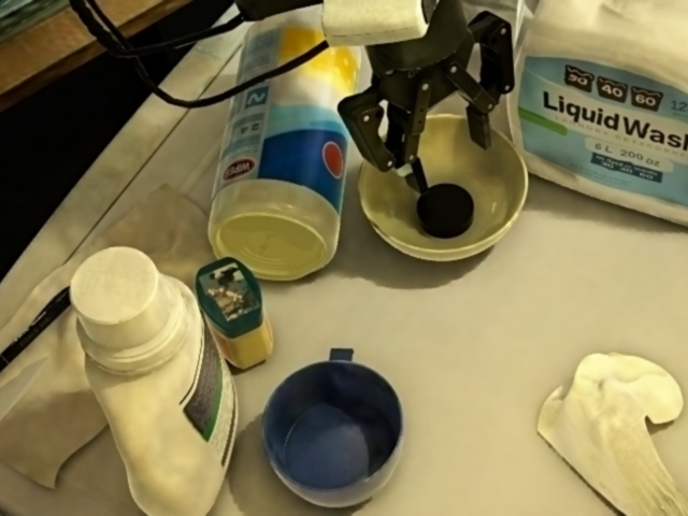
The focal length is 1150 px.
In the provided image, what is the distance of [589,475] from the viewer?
85.2cm

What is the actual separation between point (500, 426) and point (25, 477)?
374mm

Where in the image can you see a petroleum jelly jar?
(259,347)

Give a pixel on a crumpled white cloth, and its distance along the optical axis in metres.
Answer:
(613, 389), 0.846 metres

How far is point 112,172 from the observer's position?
106.0 cm

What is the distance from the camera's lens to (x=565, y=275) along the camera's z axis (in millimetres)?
955

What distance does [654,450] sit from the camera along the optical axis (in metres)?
0.82

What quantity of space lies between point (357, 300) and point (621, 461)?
10.14 inches

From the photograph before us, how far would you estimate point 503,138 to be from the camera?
0.97m

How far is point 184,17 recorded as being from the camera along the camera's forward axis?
2.60 m

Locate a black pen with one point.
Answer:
[0, 361]

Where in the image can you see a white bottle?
[154, 414]

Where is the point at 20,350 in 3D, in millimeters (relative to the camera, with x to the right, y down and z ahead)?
(-269, 77, 958)

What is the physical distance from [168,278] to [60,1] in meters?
0.77

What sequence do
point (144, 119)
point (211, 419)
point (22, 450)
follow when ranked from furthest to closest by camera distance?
point (144, 119)
point (22, 450)
point (211, 419)

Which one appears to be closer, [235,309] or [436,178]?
[235,309]

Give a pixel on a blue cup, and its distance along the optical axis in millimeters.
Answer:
[349,450], 888 millimeters

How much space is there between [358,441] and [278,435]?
0.203 feet

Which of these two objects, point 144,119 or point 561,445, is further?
point 144,119

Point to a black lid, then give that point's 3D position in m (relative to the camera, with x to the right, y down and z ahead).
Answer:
[445, 212], at (0.087, -0.039, 0.980)

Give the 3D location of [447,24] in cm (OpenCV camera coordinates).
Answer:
(7.0, -15.7, 77.1)

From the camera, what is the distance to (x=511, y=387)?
35.67 inches

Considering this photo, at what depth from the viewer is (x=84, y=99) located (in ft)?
8.19
